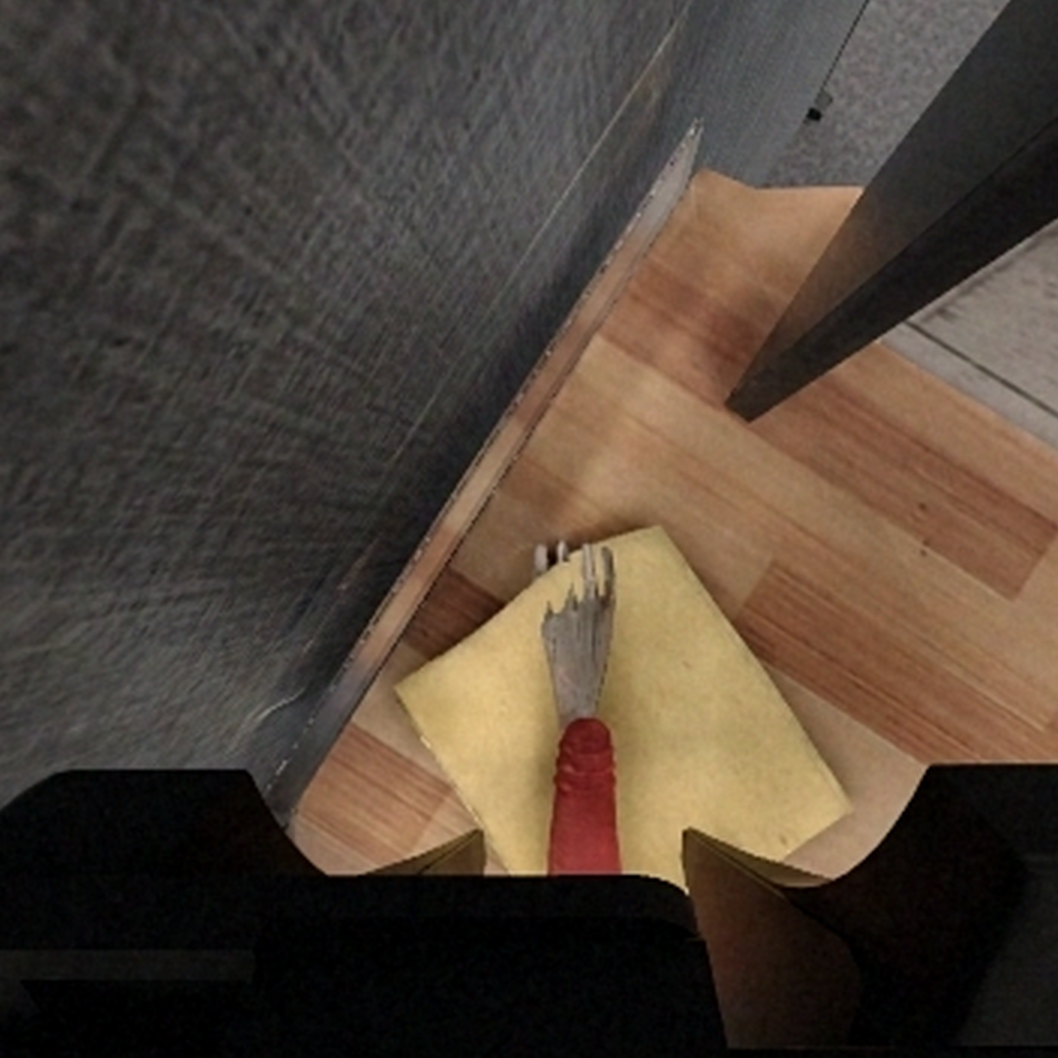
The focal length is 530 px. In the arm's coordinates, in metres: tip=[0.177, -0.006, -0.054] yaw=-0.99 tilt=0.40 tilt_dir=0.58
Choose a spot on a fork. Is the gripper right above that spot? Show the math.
Fork: at (575, 644)
Spot straight below the gripper: (583, 829)
Error right in the image ≈ -0.001 m
Error up in the image ≈ 0.052 m
Image right, in the arm's axes = (cos(yaw), sin(yaw)) = (cos(-0.99), sin(-0.99)) = (0.549, -0.836)
Image up, in the arm's axes = (-sin(yaw), cos(yaw)) = (0.836, 0.549)
Move = error right * image right + error up * image up = -0.001 * (0.549, -0.836) + 0.052 * (0.836, 0.549) = (0.043, 0.029) m
Goal = tip + move = (0.177, -0.006) + (0.043, 0.029) = (0.220, 0.023) m
Length of the move = sqrt(0.043^2 + 0.029^2) = 0.052 m
Lined up (within 0.02 m)? 0.052 >= 0.02, so no
